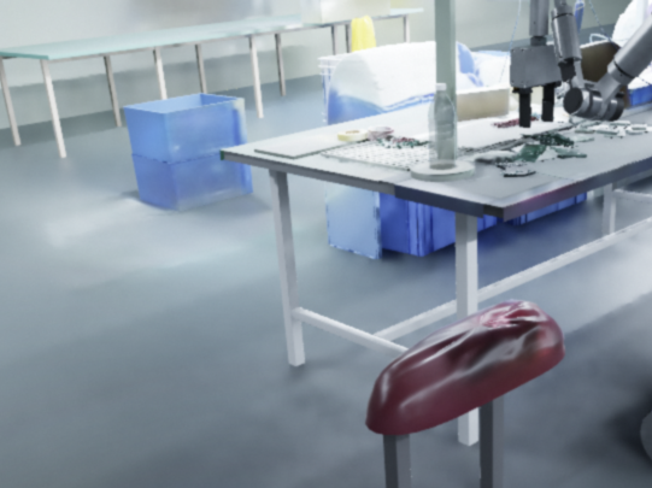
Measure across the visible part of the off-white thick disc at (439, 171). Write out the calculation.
Physical span ≈ 15.6 cm
Endpoints: (409, 172), (475, 170)
Span in the image = √((475 - 409)² + (172 - 170)²) = 66 px
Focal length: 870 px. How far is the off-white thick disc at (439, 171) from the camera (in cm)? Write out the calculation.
Depth = focal length × physical span / span in the image = 870 × 15.6 / 66 = 205.6 cm
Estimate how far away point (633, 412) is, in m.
2.464
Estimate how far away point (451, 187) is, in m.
1.983
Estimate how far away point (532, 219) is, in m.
4.238
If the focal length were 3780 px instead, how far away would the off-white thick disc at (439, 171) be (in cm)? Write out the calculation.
Depth = focal length × physical span / span in the image = 3780 × 15.6 / 66 = 893.5 cm
